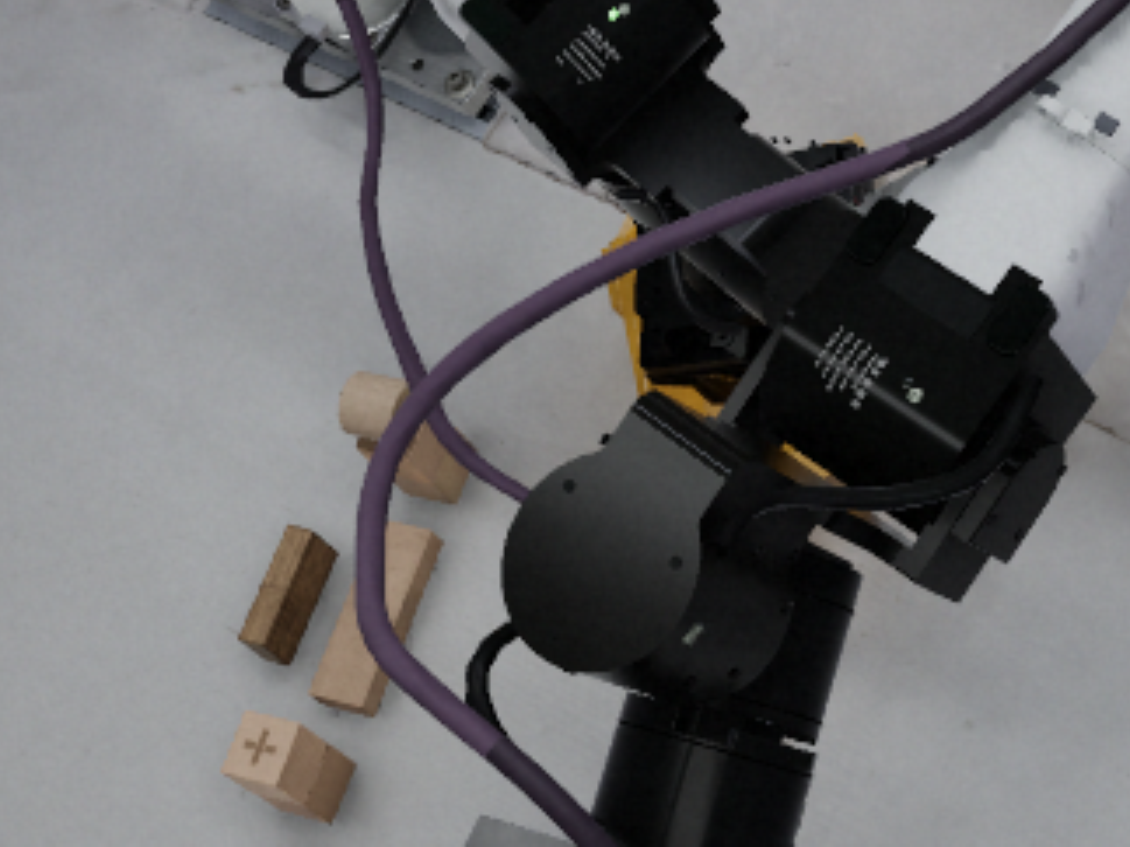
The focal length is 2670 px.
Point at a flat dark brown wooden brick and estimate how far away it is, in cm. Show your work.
Location: (309, 554)
Endpoints: (261, 657), (315, 532)
Span in the image = √((315 - 261)² + (657 - 532)²) = 136 px
Real span ≈ 6.3 cm
Depth = focal length · real span / span in the image = 2670 · 6.3 / 136 = 123.7 cm
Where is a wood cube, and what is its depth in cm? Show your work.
Location: (281, 768)
Endpoints: (234, 741), (315, 773)
Span in the image = √((315 - 234)² + (773 - 741)²) = 87 px
Real span ≈ 3.9 cm
Depth = focal length · real span / span in the image = 2670 · 3.9 / 87 = 119.7 cm
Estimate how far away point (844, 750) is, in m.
1.180
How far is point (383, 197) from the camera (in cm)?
139.2
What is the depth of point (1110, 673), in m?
1.165
